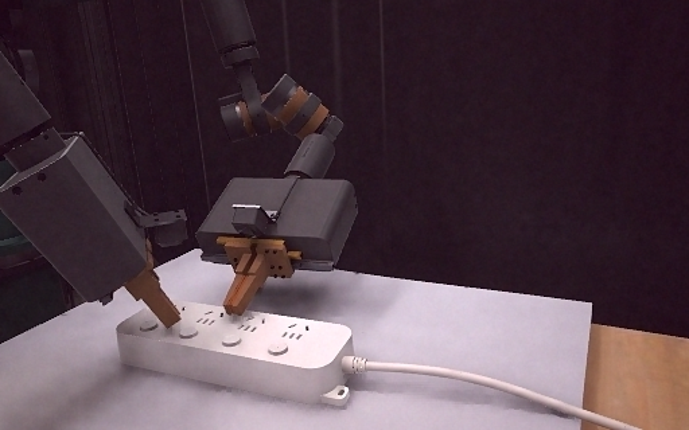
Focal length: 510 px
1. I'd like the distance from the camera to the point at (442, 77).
142.1 cm
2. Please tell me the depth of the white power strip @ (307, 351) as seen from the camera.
38.3 cm
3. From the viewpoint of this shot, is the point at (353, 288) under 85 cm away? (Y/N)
Y
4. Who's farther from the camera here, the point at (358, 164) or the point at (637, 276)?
The point at (358, 164)
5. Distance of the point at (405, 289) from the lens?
54.9 cm
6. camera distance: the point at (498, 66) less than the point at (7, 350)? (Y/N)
N
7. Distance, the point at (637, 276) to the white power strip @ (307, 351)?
123.7 cm
